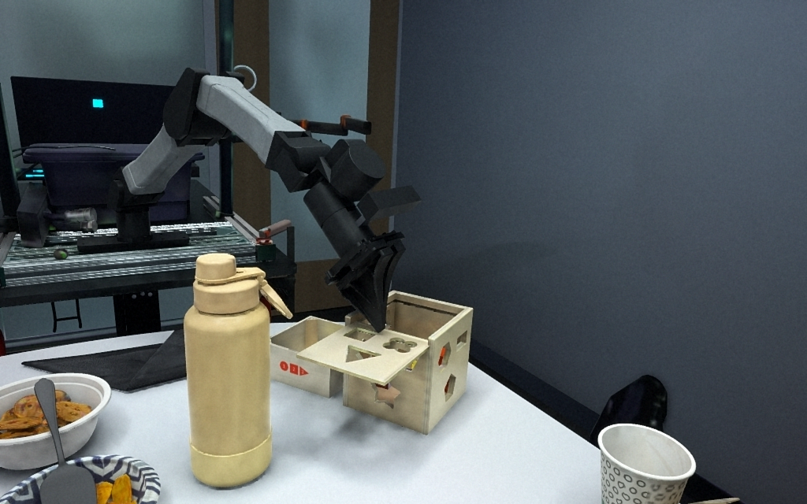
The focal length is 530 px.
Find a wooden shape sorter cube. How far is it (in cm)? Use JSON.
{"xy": [407, 327], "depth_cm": 85.3}
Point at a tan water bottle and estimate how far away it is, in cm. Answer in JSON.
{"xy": [217, 431], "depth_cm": 57.7}
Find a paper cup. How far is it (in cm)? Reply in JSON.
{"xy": [639, 462], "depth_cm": 58.1}
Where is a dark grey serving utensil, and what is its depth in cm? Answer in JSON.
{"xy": [68, 486], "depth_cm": 54.3}
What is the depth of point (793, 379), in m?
1.434
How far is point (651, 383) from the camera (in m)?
1.783
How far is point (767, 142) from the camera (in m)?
1.432
